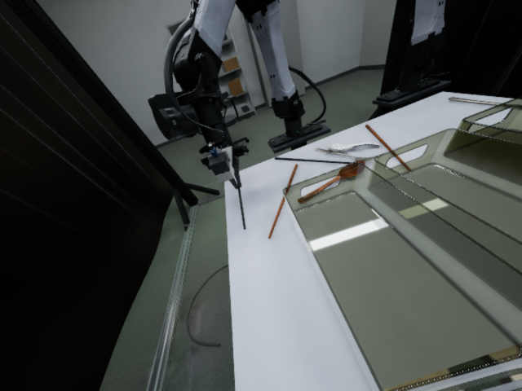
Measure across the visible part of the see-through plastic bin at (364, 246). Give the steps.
Physical size ≈ 16.1 cm
Opposite edges: (333, 312), (481, 244)
Size in the image = √((481 - 333)² + (312 - 244)²) = 163 px
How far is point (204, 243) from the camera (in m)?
1.168
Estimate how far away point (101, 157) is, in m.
1.184
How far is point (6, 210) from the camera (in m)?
0.633
